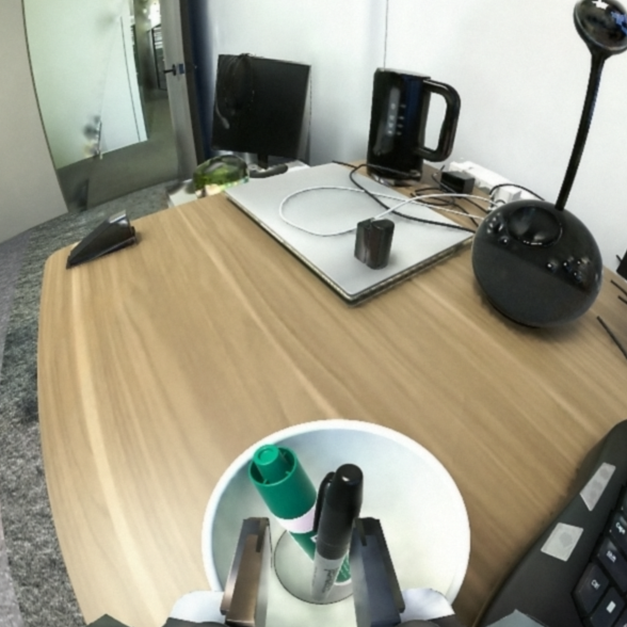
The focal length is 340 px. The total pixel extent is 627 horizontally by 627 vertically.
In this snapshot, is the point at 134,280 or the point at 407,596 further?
the point at 134,280

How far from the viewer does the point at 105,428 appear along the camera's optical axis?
219 mm

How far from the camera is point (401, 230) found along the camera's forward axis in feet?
1.30

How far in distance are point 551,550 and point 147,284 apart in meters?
0.43

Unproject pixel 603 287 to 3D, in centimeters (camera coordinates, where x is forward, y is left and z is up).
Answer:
(36.4, -42.6, 3.4)

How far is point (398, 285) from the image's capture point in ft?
1.15

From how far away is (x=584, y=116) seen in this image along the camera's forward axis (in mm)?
195

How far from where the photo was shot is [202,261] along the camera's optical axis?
0.38 m

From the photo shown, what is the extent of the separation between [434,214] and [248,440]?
1.237ft

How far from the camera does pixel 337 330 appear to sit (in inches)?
11.90

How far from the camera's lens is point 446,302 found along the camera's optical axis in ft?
1.09

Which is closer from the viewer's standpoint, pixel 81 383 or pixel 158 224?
pixel 81 383

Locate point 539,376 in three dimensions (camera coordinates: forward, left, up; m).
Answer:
(0.261, -0.210, -0.060)

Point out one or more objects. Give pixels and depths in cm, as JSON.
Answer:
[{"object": "silver laptop", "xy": [411, 235], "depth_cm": 39.0}, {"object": "small black block", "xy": [370, 248], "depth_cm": 32.5}, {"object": "black kettle", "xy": [404, 114], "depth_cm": 45.8}, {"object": "marker", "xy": [331, 571], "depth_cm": 10.4}]

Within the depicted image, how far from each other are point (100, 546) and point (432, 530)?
205 millimetres

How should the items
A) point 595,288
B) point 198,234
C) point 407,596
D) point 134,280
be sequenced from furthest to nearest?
1. point 198,234
2. point 134,280
3. point 595,288
4. point 407,596

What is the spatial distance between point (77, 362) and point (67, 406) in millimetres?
51

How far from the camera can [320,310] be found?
0.32 m
